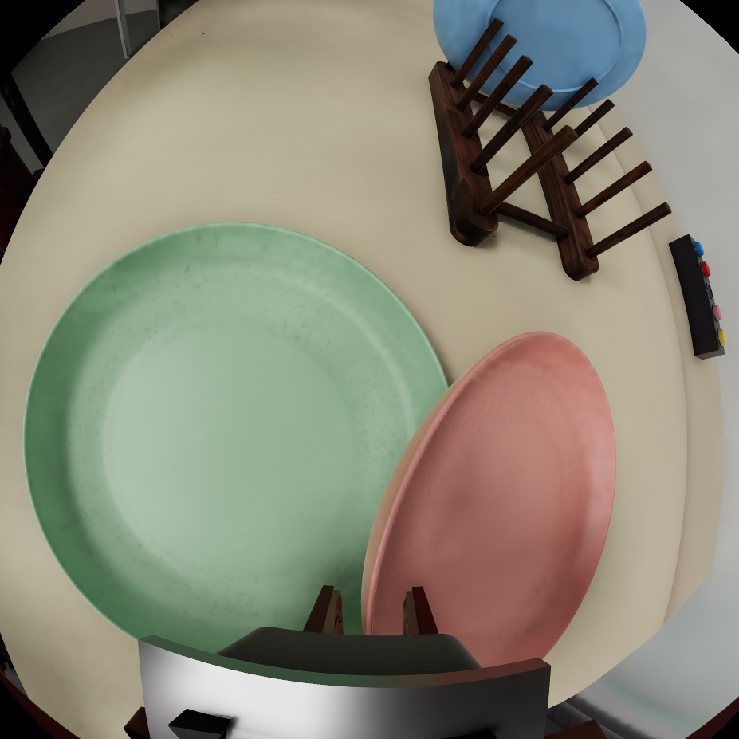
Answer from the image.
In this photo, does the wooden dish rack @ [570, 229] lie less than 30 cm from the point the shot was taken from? Yes
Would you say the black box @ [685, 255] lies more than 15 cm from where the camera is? Yes
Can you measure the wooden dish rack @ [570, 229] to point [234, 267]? 23.2 cm
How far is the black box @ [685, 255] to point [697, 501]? 32.9 cm
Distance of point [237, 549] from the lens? 12.4 cm
